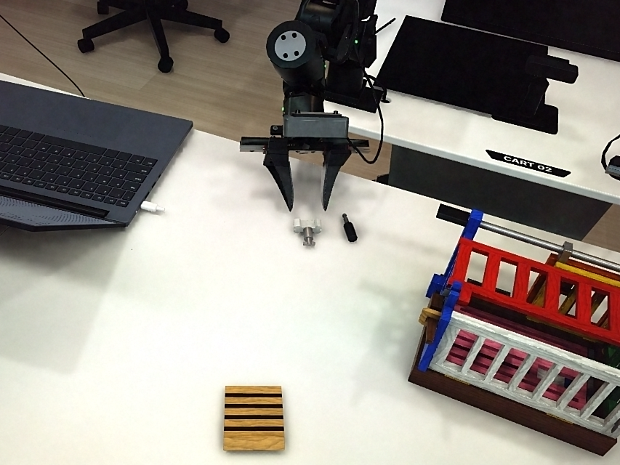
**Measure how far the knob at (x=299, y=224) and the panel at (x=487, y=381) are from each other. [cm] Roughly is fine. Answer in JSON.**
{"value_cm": 29}

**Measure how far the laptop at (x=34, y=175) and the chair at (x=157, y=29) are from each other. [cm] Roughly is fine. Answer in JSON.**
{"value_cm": 188}

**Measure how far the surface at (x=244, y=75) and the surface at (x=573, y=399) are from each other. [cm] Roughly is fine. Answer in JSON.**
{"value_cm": 212}

